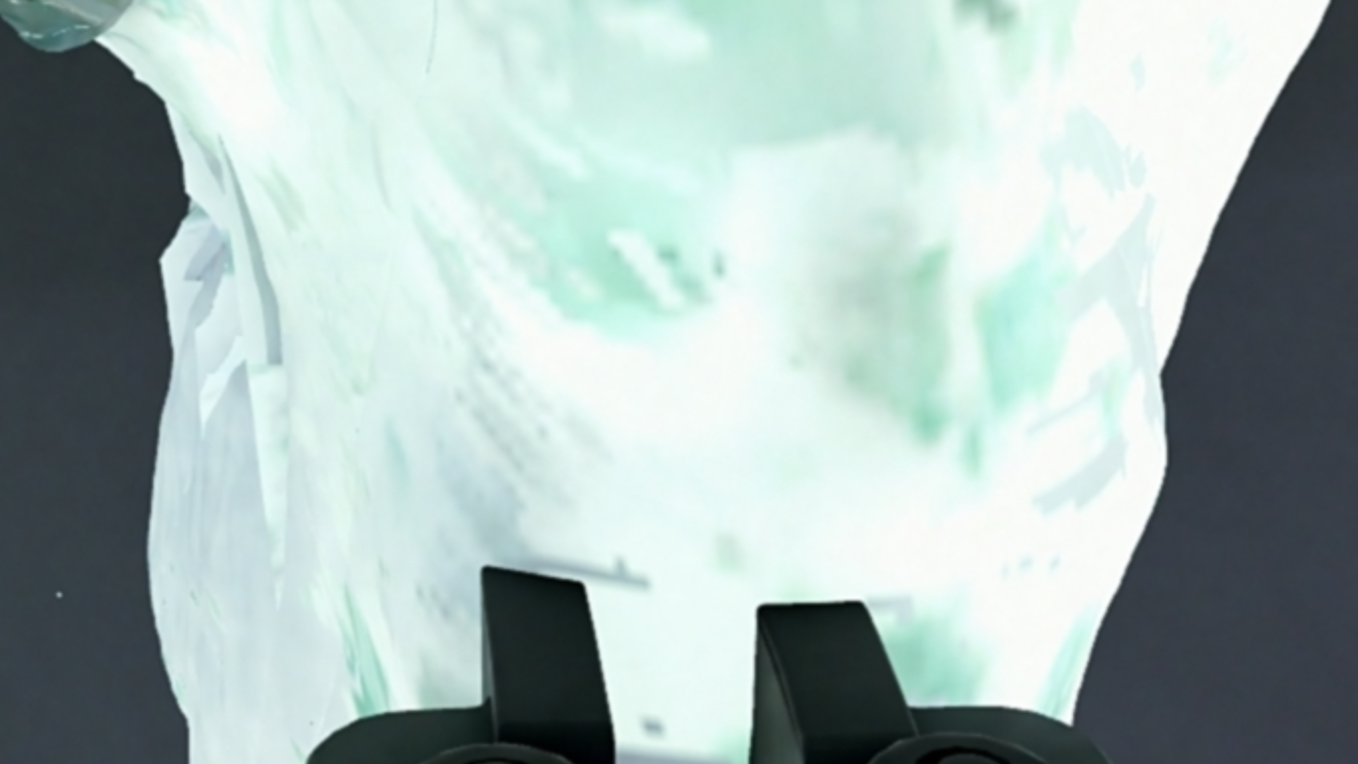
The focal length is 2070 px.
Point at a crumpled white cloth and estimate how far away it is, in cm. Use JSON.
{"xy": [658, 142], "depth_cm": 13.1}
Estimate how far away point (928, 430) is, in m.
0.139
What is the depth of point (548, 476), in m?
0.142
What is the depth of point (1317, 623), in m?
0.323
